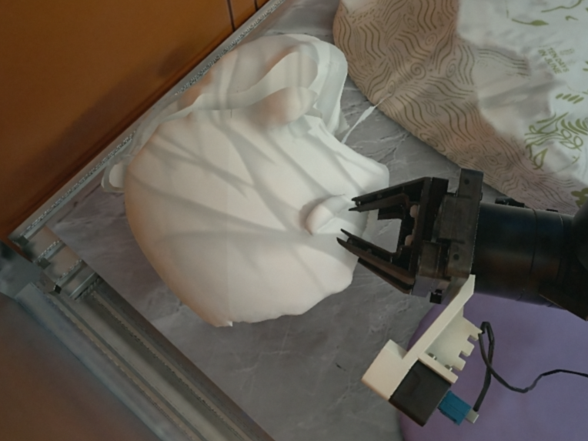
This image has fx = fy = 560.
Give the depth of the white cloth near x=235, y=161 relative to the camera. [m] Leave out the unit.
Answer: 0.37
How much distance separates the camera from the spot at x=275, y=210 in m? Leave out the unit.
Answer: 0.36
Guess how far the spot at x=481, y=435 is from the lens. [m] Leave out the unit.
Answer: 0.42
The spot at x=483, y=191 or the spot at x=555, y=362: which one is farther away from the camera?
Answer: spot at x=483, y=191
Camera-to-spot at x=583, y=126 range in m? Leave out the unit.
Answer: 0.48
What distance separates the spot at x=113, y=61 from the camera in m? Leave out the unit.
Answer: 0.52
